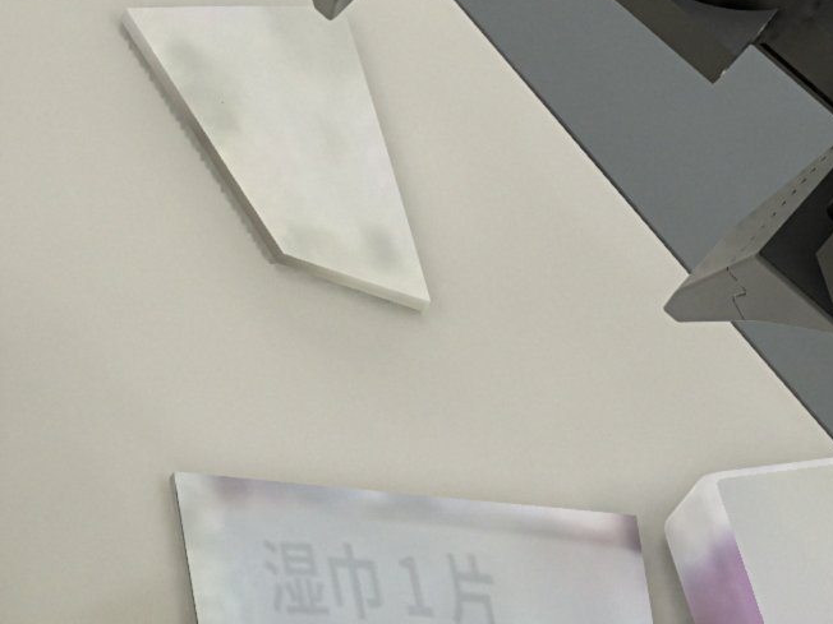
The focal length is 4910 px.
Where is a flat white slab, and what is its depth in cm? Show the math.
Position in the image: (270, 86)
Endpoints: (227, 6), (423, 311)
Apparent span = √((423 - 227)² + (311 - 6)²) = 363 px
True span ≈ 7.8 cm
Distance from the camera = focal length · true span / apparent span = 4910 · 7.8 / 363 = 105.5 cm
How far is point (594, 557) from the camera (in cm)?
96.3
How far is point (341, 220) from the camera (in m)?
0.987
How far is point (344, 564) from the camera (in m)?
0.930
